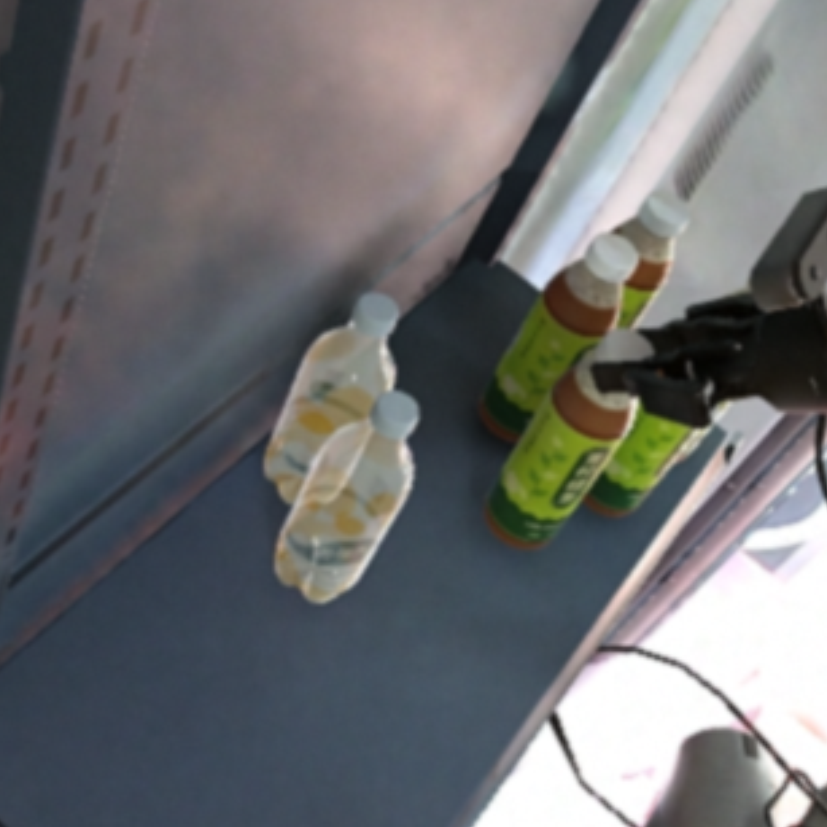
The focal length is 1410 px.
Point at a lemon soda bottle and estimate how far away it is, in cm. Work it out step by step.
Pixel: (338, 537)
Opposite edges: (300, 490), (384, 532)
Apparent size = sqrt((384 - 300)**2 + (532 - 490)**2) = 94 px
Physical size ~ 6.5 cm
Distance = focal length * physical size / apparent size = 1410 * 6.5 / 94 = 97.5 cm
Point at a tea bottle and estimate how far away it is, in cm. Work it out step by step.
Pixel: (556, 464)
Opposite edges: (525, 433), (593, 479)
Apparent size = sqrt((593 - 525)**2 + (479 - 433)**2) = 82 px
Physical size ~ 6.1 cm
Distance = focal length * physical size / apparent size = 1410 * 6.1 / 82 = 104.9 cm
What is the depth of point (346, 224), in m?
0.96
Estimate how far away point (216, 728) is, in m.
0.96
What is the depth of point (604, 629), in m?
1.15
